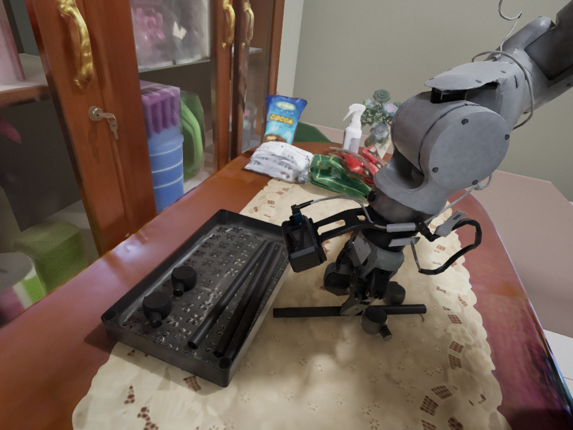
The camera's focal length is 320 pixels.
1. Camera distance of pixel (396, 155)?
~373 millimetres.
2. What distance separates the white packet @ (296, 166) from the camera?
~773 millimetres.
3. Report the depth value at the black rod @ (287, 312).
~431 millimetres.
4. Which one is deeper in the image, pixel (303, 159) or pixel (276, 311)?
Pixel (303, 159).
